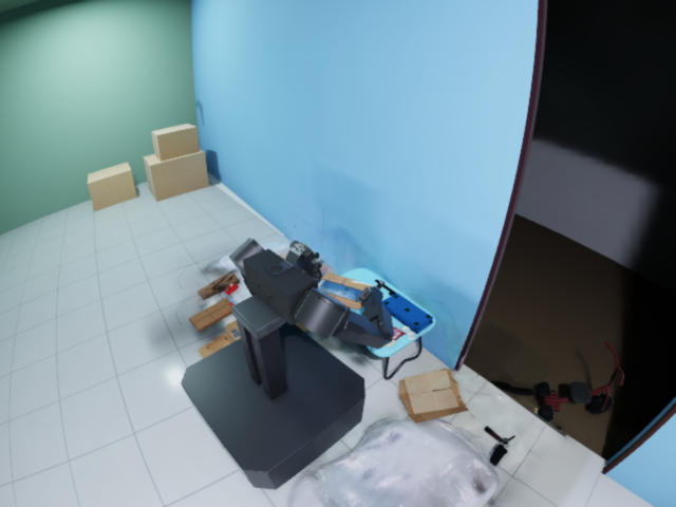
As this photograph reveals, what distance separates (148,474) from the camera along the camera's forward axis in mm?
1020

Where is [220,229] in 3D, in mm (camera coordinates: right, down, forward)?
(-1082, -218, 2882)

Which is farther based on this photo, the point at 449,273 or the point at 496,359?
the point at 496,359

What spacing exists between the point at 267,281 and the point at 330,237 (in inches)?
49.02

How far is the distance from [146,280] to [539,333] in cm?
284.3

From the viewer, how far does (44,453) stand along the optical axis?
0.935 m

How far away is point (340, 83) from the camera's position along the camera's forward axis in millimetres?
1623

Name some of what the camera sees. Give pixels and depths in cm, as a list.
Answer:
- folded parcel (202, 320): 184.5 cm
- brown cardboard packaging (326, 275): 184.7 cm
- cardboard sheets (427, 398): 140.2 cm

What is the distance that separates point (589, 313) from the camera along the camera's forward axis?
6.625 feet

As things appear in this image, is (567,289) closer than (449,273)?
No

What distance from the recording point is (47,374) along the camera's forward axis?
1335 mm

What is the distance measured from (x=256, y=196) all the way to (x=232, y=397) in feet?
7.430

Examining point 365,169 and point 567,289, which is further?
point 567,289

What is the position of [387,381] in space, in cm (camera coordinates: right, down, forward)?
(24.6, 64.4, 155.2)

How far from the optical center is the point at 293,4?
169.1 cm

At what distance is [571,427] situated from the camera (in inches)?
49.67

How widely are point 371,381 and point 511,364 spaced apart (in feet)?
2.851

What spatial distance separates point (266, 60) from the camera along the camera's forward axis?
2167 millimetres
